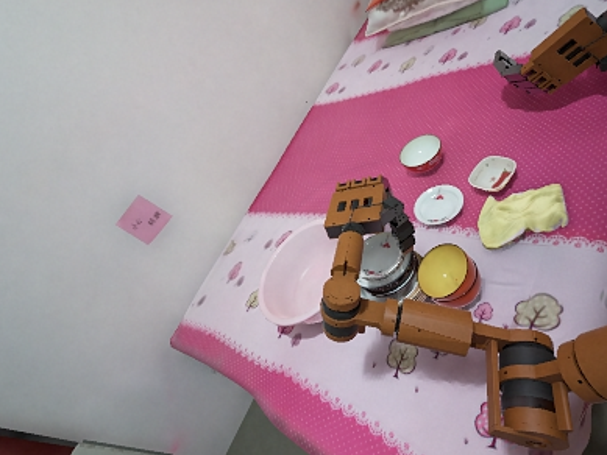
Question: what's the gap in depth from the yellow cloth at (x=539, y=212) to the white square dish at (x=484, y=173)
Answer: approx. 15.6 cm

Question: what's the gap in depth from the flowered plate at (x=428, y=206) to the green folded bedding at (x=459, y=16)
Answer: approx. 42.9 cm

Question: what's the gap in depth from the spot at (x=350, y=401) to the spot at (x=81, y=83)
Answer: approx. 42.7 cm

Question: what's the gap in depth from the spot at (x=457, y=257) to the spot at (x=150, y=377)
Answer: approx. 65.6 cm

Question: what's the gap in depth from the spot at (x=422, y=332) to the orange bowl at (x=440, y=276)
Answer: approx. 29.0 cm

